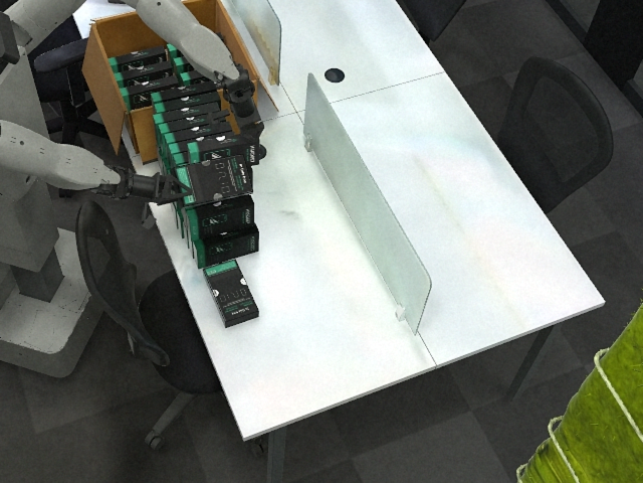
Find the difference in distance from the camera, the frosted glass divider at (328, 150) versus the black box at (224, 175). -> ~1.8 ft
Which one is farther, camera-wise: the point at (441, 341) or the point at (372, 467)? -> the point at (372, 467)
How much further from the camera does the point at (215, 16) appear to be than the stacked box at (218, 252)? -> ~1.7 ft
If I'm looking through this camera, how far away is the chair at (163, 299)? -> ~9.7 ft
